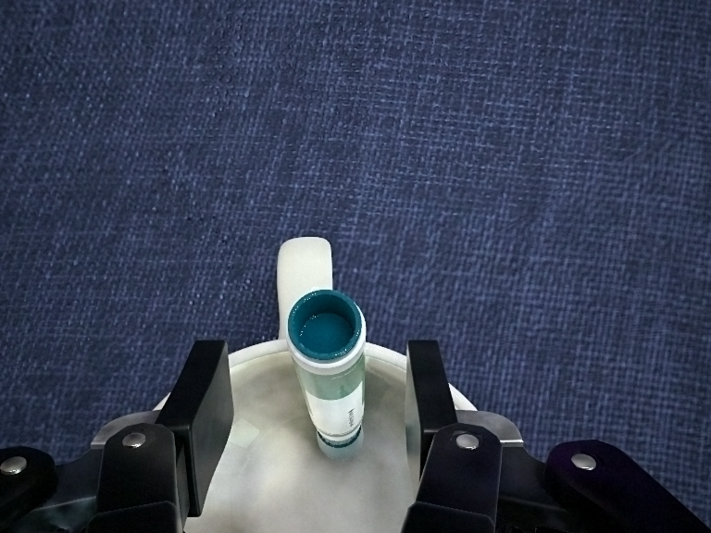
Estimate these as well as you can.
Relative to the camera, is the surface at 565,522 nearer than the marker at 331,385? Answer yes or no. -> Yes
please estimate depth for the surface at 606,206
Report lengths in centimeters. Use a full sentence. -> In this image, the depth of the surface at 606,206 is roughly 28.4 centimeters.
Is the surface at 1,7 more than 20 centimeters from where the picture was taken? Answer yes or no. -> Yes
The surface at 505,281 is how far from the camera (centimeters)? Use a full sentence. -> The depth of the surface at 505,281 is 27.9 centimeters.
